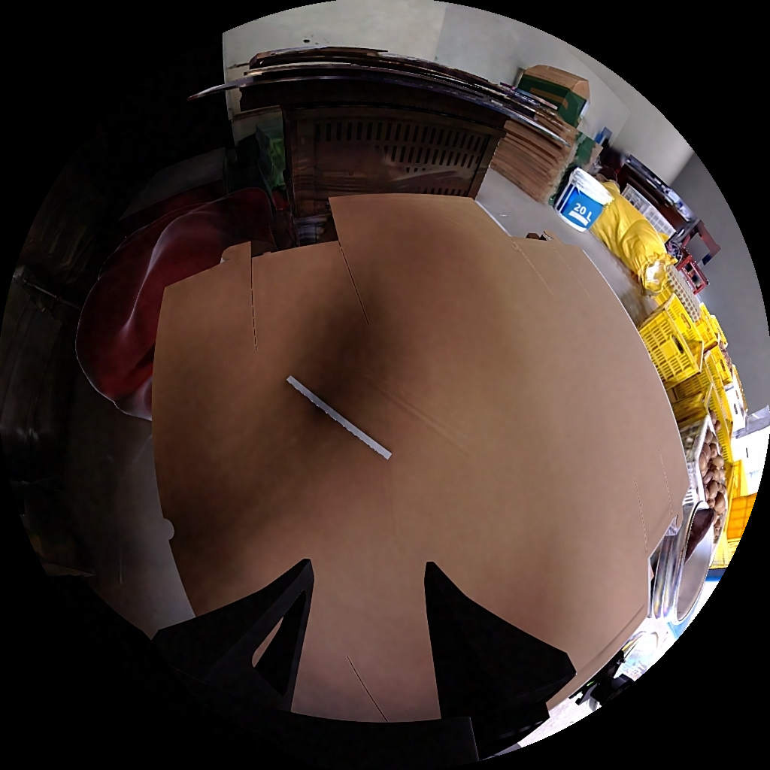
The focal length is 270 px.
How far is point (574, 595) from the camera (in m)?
0.191
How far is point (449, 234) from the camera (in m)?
0.373
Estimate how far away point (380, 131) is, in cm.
34.4
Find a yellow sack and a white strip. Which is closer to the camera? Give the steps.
Yellow sack: pixel (647, 253), depth: about 90.7 cm
White strip: pixel (333, 414), depth: about 23.9 cm
Compare the depths: 23.9 < 90.7
Closer: white strip
